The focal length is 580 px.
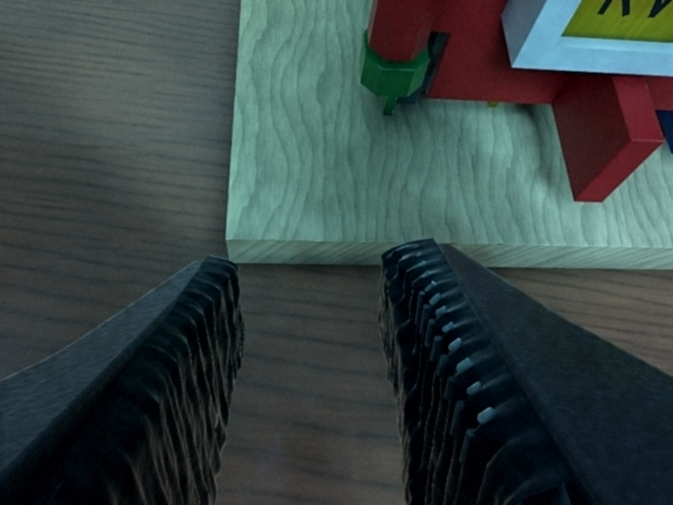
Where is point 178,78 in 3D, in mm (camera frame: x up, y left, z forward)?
(61, 56, 205)

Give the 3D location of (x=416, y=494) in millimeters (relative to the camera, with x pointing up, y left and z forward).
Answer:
(-29, -10, 70)

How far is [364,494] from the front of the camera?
0.497 feet

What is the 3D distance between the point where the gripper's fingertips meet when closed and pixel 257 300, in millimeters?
85

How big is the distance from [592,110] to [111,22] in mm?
169

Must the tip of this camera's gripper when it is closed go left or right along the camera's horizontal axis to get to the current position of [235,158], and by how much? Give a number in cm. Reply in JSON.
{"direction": "left", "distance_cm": 2.7}

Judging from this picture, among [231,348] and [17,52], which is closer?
[231,348]

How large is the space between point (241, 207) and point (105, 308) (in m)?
0.049

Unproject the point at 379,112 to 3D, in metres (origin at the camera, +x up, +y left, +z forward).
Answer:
(0.045, -0.014, 0.185)

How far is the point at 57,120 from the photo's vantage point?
0.193m

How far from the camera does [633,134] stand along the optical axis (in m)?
0.127

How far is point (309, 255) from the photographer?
0.172m

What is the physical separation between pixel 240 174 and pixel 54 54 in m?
0.091

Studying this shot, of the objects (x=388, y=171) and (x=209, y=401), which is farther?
(x=388, y=171)

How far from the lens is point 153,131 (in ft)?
0.638

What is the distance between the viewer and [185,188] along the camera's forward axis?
0.186 meters

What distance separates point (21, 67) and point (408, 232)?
0.480 feet

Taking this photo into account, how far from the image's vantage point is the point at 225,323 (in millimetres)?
81

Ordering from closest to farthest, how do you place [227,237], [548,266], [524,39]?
1. [524,39]
2. [227,237]
3. [548,266]

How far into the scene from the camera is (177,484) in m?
0.059

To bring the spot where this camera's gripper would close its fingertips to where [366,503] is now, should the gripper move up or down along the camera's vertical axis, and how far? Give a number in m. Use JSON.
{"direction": "down", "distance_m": 0.061}

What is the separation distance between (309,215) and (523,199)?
65 mm

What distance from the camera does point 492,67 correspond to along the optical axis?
15.1cm

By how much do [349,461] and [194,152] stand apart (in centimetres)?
10.8

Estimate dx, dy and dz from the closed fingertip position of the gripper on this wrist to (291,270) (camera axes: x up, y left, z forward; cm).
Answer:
(-0.1, 1.0, 8.7)

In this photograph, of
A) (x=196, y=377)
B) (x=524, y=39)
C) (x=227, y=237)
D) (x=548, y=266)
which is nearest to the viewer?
(x=196, y=377)

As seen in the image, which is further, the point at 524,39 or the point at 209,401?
the point at 524,39
